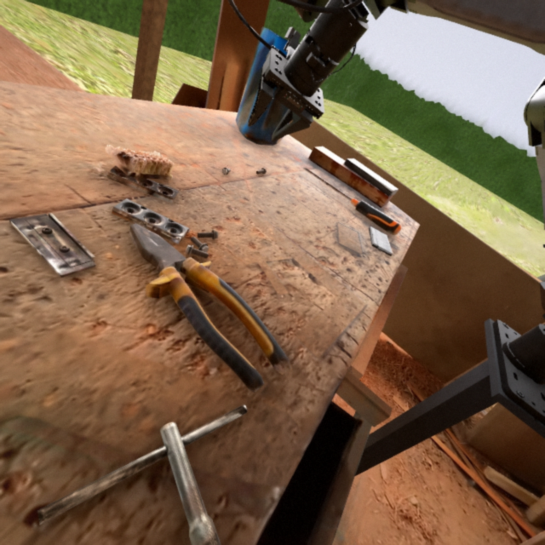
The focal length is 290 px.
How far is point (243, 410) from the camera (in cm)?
23.1
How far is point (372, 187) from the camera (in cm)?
82.1
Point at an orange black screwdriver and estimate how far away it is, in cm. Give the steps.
Location: (392, 226)
Edges: (303, 167), (399, 231)
Span in the image = sqrt((399 - 303)^2 + (231 - 167)^2) = 115 px
Physical span: about 29.2 cm
Depth = focal length * physical span / span in the image = 290 * 29.2 / 115 = 73.6 cm
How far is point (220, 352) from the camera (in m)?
0.249
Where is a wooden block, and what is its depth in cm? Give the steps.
Location: (319, 159)
Edges: (312, 150), (388, 201)
Span in the image = sqrt((388 - 312)^2 + (201 - 150)^2) = 92 px
Physical span: about 27.0 cm
Depth = focal length * physical span / span in the image = 290 * 27.0 / 92 = 85.1 cm
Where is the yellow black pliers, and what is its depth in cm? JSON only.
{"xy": [212, 283], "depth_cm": 29.4}
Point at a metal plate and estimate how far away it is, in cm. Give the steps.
Location: (140, 216)
Edges: (116, 204), (184, 236)
Span in the image = sqrt((184 - 116)^2 + (236 - 204)^2) = 75 px
Physical span: about 8.6 cm
Depth = focal length * physical span / span in the image = 290 * 8.6 / 75 = 33.3 cm
